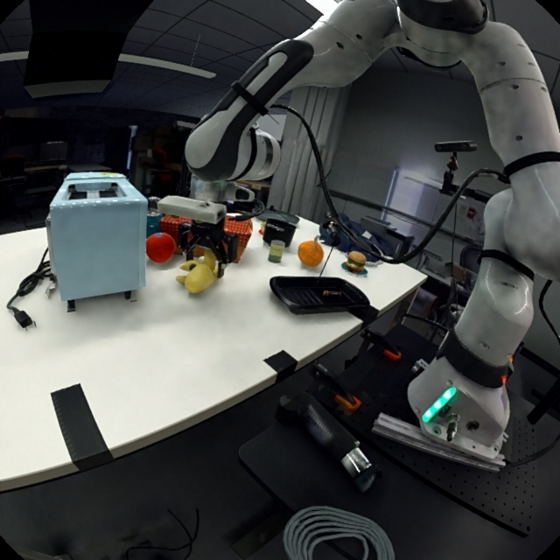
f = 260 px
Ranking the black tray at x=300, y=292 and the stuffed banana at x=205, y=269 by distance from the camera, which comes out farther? the black tray
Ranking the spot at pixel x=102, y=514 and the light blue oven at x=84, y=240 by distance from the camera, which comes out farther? the spot at pixel x=102, y=514
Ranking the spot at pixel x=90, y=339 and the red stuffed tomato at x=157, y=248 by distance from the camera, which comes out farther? the red stuffed tomato at x=157, y=248
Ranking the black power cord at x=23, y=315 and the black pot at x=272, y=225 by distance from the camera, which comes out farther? the black pot
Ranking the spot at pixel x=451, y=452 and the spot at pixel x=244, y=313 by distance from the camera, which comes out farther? the spot at pixel x=244, y=313
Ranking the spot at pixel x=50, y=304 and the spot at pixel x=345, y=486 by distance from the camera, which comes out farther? the spot at pixel x=50, y=304
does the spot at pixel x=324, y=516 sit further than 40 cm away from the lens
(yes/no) no
